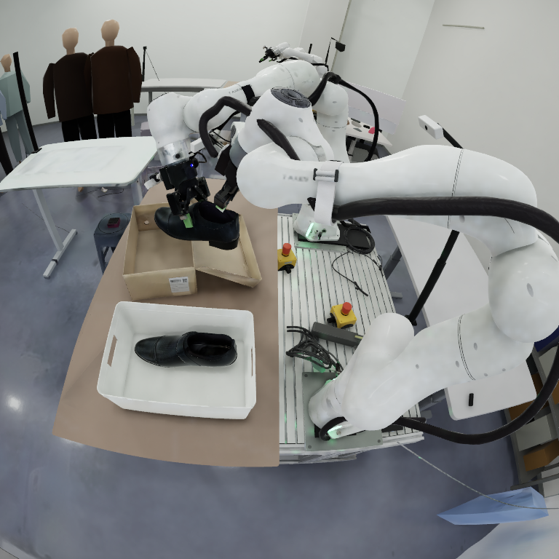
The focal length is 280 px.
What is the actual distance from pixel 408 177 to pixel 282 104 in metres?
0.223

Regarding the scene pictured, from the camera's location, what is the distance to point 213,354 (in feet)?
2.196

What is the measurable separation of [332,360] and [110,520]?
1405mm

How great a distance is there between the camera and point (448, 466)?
1292mm

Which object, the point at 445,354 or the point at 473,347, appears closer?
the point at 473,347

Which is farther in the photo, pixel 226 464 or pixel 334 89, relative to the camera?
pixel 334 89

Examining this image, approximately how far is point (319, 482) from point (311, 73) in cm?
176.7

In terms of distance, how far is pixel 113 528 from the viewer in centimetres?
81.2

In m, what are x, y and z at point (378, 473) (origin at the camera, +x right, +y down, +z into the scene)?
(0.572, 1.117, 1.258)

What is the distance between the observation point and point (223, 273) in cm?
77.7

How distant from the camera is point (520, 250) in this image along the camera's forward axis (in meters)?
0.229

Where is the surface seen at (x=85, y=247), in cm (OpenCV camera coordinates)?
(-162.8, -26.6, 193.1)

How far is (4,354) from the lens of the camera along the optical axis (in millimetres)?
1195

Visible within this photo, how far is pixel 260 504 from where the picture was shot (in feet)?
3.552

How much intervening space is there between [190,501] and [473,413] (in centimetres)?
132.8

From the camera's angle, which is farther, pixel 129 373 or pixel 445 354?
pixel 129 373

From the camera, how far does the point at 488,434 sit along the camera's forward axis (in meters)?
0.320

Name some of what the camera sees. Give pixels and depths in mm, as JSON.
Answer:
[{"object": "dark grey bar", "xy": [337, 338], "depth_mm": 904}, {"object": "emergency stop button", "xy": [340, 316], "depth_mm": 946}, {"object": "black shoe", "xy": [219, 234], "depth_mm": 686}]
